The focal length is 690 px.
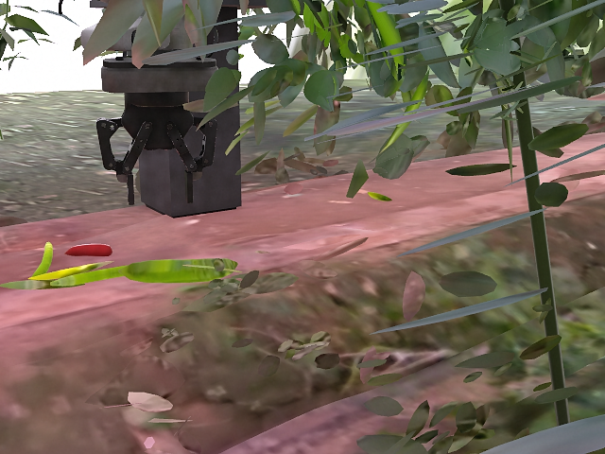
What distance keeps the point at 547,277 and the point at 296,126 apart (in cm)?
30.0

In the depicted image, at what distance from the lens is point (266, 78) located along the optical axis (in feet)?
1.66

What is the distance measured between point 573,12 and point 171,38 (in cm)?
58.8

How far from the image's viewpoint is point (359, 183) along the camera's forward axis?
0.47m

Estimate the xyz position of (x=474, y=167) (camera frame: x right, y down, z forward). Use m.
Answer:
(0.156, -0.054, 0.628)

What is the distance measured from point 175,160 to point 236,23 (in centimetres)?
24.2

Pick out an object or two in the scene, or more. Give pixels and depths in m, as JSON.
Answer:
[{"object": "dry fallen leaf", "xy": [154, 402], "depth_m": 0.630}, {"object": "long green pepper", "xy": [40, 270], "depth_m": 0.839}, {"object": "small red pepper", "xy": [95, 249], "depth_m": 0.920}]

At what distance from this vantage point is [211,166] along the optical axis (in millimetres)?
1143

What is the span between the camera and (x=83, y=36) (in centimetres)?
73.9

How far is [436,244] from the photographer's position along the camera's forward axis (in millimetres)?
224

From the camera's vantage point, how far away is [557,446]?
229mm

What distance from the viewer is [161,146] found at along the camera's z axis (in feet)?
2.71

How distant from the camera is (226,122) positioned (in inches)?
44.94

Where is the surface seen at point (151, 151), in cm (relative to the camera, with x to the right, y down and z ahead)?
(-25.1, -12.5, 115.2)

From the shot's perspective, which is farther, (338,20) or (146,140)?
(146,140)

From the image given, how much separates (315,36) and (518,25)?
0.579ft

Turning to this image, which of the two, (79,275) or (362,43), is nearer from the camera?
(362,43)

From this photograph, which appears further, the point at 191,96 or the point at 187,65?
the point at 191,96
